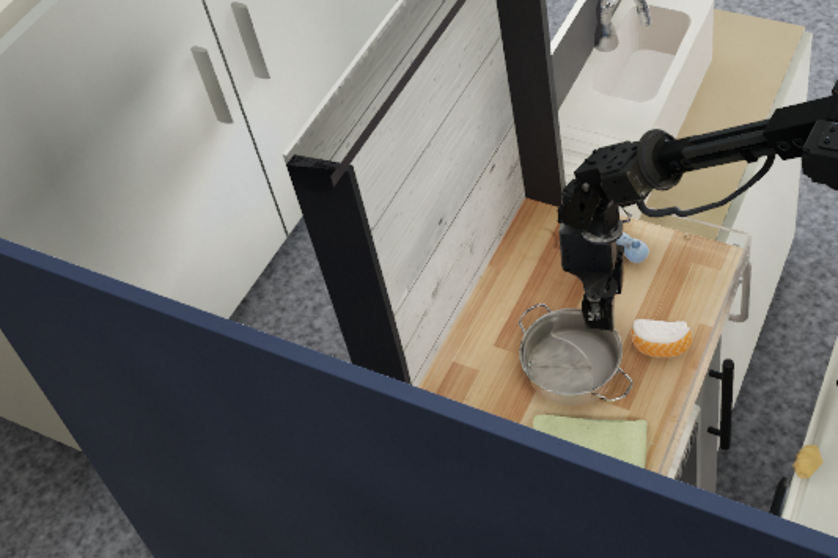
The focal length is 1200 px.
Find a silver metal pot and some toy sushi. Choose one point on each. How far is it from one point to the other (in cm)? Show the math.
Silver metal pot: pixel (573, 376), depth ≈ 114.6 cm
Toy sushi: pixel (659, 343), depth ≈ 113.2 cm
Difference in the image plane ≈ 8.7 cm
Depth difference = 114.6 - 113.2 = 1.4 cm
Distance = √(difference in the image plane² + depth difference²) = √(8.7² + 1.4²) = 8.8 cm
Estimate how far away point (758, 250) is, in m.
1.560
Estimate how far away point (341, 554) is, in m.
1.077
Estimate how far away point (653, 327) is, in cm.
114.5
